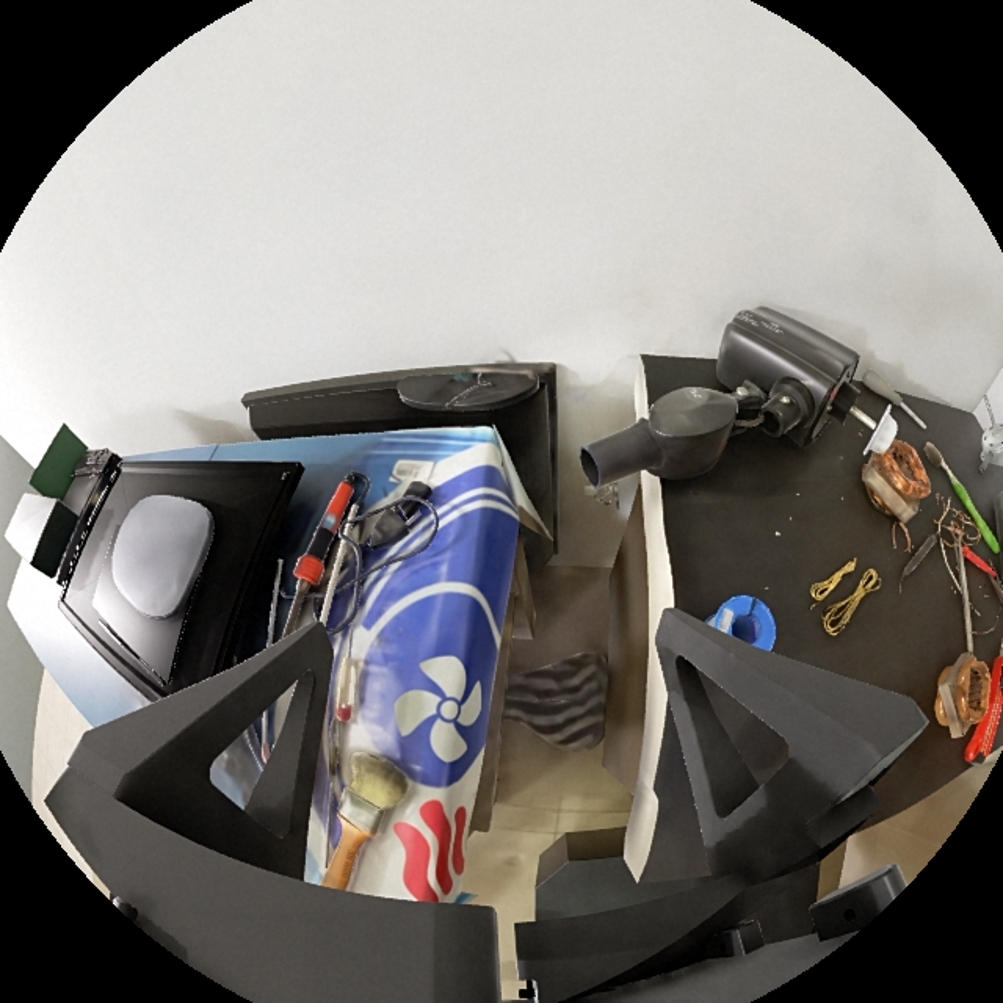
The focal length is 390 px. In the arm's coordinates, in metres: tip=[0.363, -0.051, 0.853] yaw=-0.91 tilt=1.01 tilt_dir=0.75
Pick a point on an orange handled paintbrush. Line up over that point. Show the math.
Orange handled paintbrush: at (376, 789)
Spot straight below the gripper: (546, 709)
Offset right in the image ≈ -0.129 m
Offset up in the image ≈ -0.085 m
Image right, in the arm's axes = (cos(yaw), sin(yaw)) = (cos(-0.91), sin(-0.91)) = (0.614, -0.790)
Image up, in the arm's axes = (-sin(yaw), cos(yaw)) = (0.790, 0.614)
Move = offset right · image right + offset up · image up = -0.129 · (0.614, -0.790) + (-0.085) · (0.790, 0.614) = (-0.146, 0.050) m
New position = tip + move = (0.363, -0.051) + (-0.146, 0.050) = (0.217, -0.001) m
Length of the move = √((-0.146)² + 0.050²) = 0.154 m
Lined up before the move (within 0.02 m)? 0.154 ≥ 0.02, so no
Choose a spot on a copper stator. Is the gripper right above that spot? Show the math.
Copper stator: at (900, 477)
Spot straight below the gripper: (546, 709)
Offset right in the image ≈ 0.388 m
Offset up in the image ≈ 0.105 m
Image right, in the arm's axes = (cos(yaw), sin(yaw)) = (cos(-0.91), sin(-0.91)) = (0.614, -0.790)
Image up, in the arm's axes = (-sin(yaw), cos(yaw)) = (0.790, 0.614)
Move = offset right · image right + offset up · image up = 0.388 · (0.614, -0.790) + 0.105 · (0.790, 0.614) = (0.321, -0.242) m
New position = tip + move = (0.363, -0.051) + (0.321, -0.242) = (0.684, -0.293) m
Length of the move = √(0.321² + (-0.242)²) = 0.402 m
Lined up (within 0.02 m)? 0.402 ≥ 0.02, so no
